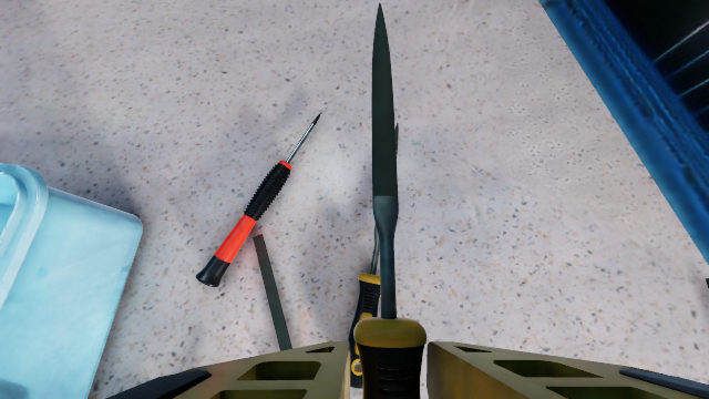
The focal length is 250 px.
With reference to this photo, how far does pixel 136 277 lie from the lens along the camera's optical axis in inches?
6.80

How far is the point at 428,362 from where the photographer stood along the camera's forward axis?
0.062m

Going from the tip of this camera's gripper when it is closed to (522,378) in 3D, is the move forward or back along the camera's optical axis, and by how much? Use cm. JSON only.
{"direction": "back", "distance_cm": 3.0}

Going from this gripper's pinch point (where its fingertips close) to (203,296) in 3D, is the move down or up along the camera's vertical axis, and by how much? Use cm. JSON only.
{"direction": "down", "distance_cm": 2.2}

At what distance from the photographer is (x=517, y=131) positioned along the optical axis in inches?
7.72

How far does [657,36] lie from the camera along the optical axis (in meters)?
0.214

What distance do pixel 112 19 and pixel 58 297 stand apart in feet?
0.877

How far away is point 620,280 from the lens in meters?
0.162

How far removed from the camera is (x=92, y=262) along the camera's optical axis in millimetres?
146

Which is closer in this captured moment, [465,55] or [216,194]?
[216,194]

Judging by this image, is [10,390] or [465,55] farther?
[465,55]

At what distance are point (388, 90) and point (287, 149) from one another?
130 mm

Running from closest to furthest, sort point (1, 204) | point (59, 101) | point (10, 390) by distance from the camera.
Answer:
point (10, 390)
point (1, 204)
point (59, 101)

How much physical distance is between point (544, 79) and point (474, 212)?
13.4 centimetres

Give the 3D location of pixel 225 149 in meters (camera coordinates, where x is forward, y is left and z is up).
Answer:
(0.200, 0.102, 0.040)

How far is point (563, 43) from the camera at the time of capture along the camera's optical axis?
22.0 centimetres

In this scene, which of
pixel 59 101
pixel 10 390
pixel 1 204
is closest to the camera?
pixel 10 390

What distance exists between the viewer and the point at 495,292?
16.3 cm

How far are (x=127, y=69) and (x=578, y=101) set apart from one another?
386mm

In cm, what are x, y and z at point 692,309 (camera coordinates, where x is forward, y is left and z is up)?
(15.6, -20.9, -6.8)

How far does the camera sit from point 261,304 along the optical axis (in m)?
0.165

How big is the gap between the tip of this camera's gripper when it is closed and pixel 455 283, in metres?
0.117

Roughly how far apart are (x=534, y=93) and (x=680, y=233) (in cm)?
13.6

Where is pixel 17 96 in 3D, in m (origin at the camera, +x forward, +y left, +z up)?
(0.222, 0.296, 0.090)

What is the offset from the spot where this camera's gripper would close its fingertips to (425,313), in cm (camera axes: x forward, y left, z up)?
(9.6, -3.7, -3.0)

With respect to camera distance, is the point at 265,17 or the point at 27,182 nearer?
the point at 27,182

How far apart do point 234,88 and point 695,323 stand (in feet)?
1.182
